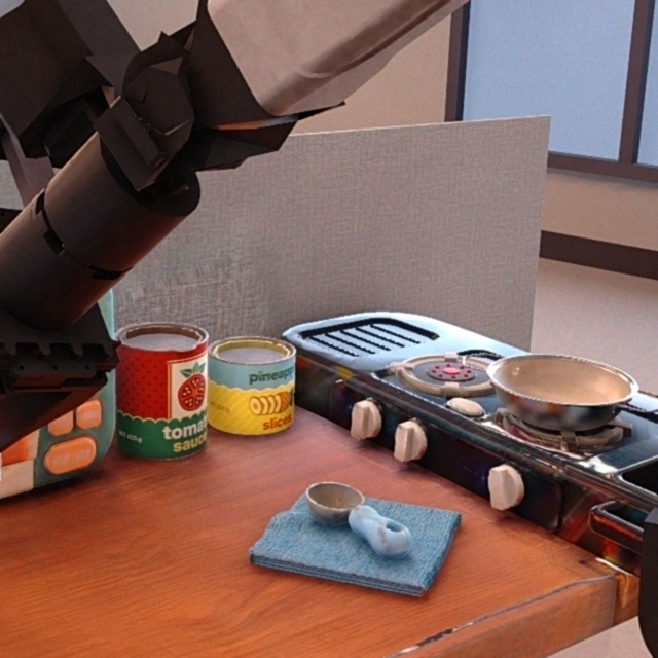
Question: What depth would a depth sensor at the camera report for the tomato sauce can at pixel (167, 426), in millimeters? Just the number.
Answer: 858

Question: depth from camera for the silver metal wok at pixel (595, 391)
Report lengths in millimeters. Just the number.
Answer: 863

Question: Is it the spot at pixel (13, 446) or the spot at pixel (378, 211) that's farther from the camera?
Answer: spot at pixel (378, 211)

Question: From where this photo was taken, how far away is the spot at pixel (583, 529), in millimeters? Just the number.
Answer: 757

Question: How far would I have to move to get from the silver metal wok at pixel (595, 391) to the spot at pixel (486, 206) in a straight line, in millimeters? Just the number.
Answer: 340

